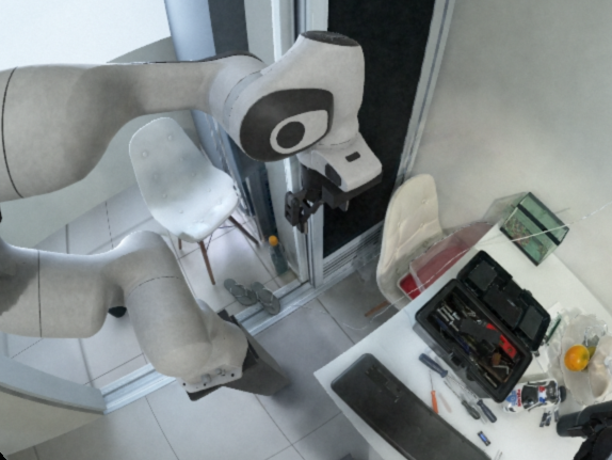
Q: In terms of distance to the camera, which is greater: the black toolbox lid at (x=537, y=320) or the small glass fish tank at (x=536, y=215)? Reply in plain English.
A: The small glass fish tank, by depth.
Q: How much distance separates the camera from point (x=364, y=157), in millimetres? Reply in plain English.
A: Maybe 364 mm.
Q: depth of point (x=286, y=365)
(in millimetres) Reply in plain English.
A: Somewhere near 1398 mm.
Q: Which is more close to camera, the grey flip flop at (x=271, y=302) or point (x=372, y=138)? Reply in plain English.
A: The closer one is point (x=372, y=138).
